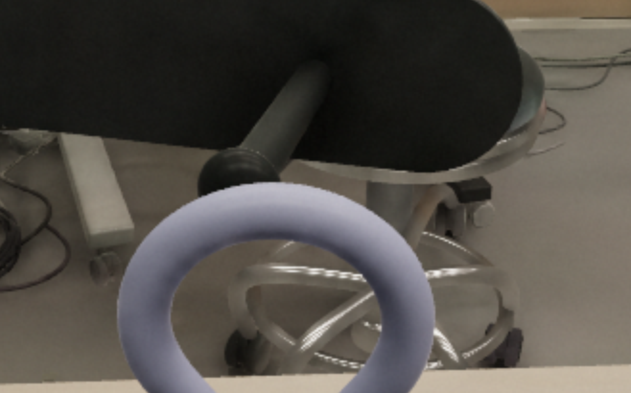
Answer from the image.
Q1. Compute the depth of pixel (94, 110) in camera coordinates. Give it in m. Digits only.
A1. 0.14

Q2. the camera and pixel (330, 296) more than 2.7m apart? (yes/no)
A2. no

Q3. pixel (206, 367) further than 3m from cam
(yes/no)
A3. no

Q4. I'd like the distance from the camera to pixel (211, 14). Give it in m. Digits only.
A4. 0.13

Q5. Which of the two, pixel (202, 252) or pixel (110, 286), is further from the camera?
A5. pixel (110, 286)

